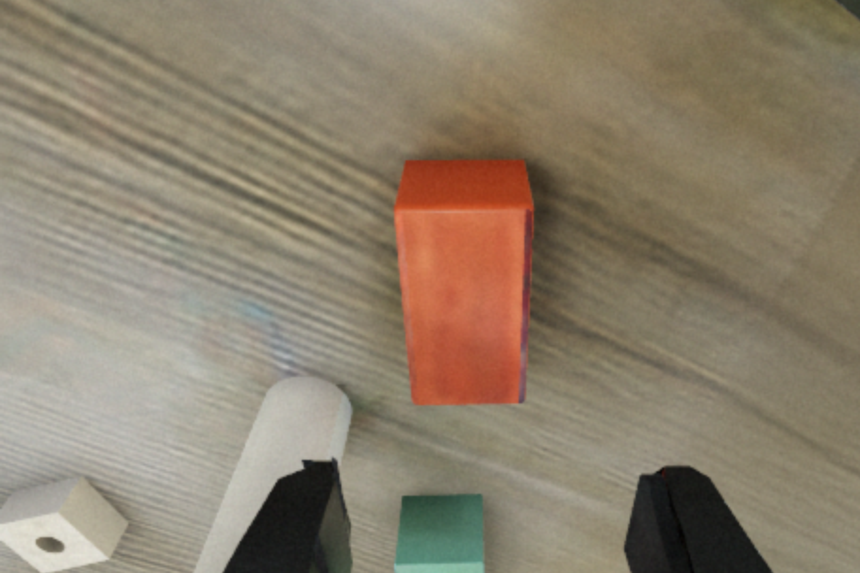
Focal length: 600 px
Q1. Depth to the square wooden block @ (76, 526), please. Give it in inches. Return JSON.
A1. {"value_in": 8}

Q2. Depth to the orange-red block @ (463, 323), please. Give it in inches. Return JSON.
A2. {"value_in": 6}

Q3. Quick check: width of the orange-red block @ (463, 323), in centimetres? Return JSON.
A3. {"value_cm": 3}

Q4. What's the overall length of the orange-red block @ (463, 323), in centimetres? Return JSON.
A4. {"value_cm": 6}

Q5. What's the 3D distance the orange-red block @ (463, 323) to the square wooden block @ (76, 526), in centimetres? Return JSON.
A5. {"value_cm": 17}

